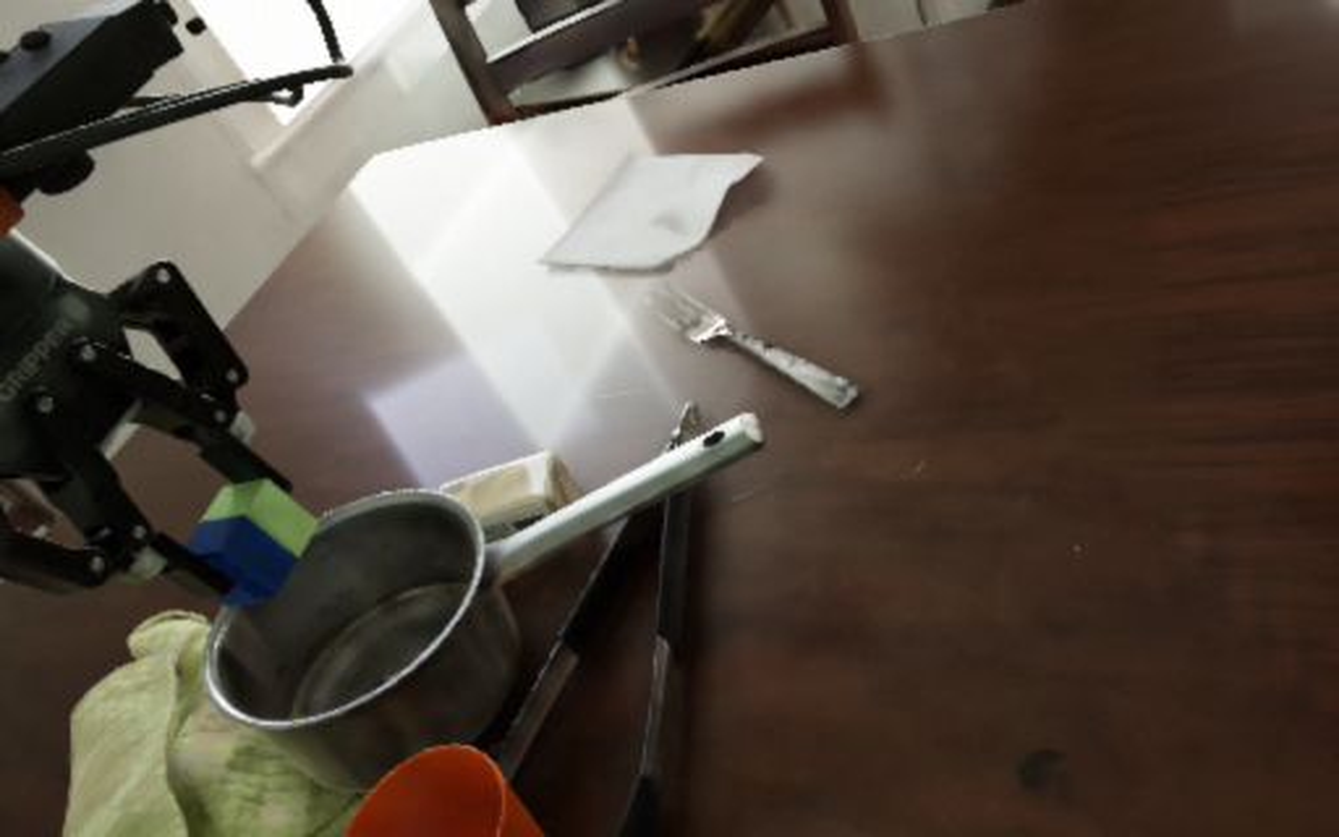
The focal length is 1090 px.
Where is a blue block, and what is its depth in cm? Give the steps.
Pixel: (213, 540)
Edge pixels: (196, 528), (276, 596)
Size in the image = sqrt((276 - 196)**2 + (596 - 528)**2) = 105 px
Physical size ~ 4.5 cm
Depth = focal length * physical size / size in the image = 1090 * 4.5 / 105 = 46.7 cm
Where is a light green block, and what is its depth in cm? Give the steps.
Pixel: (278, 519)
Edge pixels: (218, 494), (316, 530)
Size in the image = sqrt((316 - 218)**2 + (530 - 494)**2) = 104 px
Physical size ~ 4.4 cm
Depth = focal length * physical size / size in the image = 1090 * 4.4 / 104 = 46.1 cm
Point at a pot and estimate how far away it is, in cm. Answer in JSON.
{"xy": [438, 623], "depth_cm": 62.6}
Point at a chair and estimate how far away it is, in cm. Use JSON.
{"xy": [479, 69], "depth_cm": 117.2}
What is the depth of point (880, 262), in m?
0.71
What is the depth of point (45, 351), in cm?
39.5
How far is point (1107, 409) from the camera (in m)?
0.54
